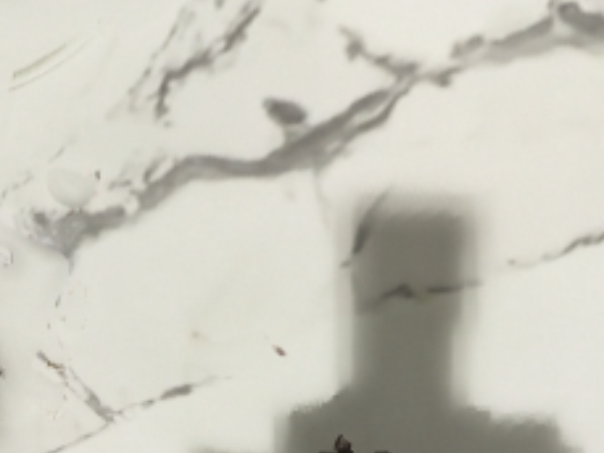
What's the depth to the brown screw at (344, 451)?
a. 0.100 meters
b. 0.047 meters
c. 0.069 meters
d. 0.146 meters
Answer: a
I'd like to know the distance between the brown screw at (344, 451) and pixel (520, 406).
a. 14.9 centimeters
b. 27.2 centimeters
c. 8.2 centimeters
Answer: c
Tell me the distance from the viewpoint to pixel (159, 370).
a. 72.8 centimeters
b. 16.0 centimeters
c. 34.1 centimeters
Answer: b
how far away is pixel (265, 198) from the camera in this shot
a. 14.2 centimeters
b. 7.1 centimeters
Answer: a
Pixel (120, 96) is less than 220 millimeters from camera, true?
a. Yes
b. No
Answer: a
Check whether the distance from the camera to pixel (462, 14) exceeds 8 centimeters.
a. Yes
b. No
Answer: a
